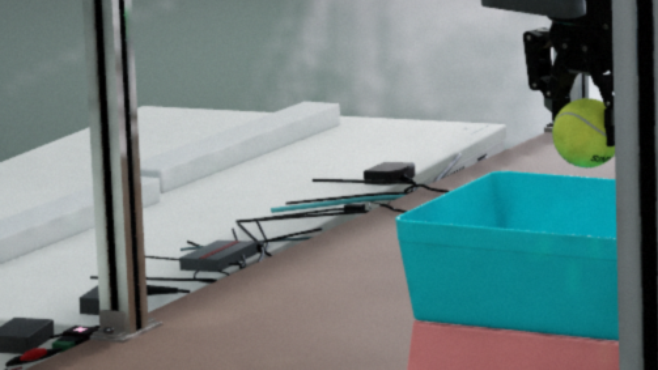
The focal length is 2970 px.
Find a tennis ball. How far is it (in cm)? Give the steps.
Pixel: (573, 137)
Endpoints: (575, 100), (588, 167)
Apparent span = √((588 - 575)² + (167 - 100)²) = 68 px
Physical span ≈ 6.6 cm
Depth = focal length × physical span / apparent span = 2970 × 6.6 / 68 = 288.3 cm
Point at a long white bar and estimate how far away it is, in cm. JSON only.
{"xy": [284, 134], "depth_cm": 434.6}
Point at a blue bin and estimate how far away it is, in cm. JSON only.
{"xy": [454, 242], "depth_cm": 288.6}
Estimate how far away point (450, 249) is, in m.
2.89
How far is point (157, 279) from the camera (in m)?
3.58
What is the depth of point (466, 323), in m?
2.91
